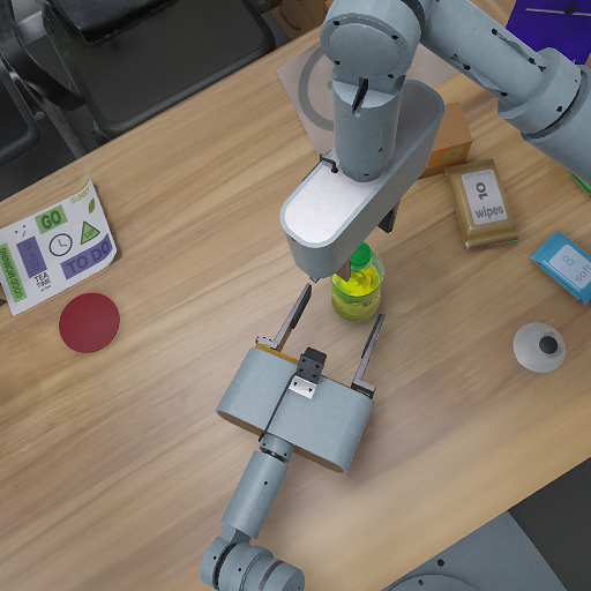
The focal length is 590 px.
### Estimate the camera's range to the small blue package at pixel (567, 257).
About 79.1 cm.

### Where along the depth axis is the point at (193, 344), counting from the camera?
It's 82.1 cm away.

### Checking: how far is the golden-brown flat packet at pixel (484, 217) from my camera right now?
80.5 cm, roughly.

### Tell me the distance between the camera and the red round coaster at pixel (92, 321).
That's 83.9 cm.

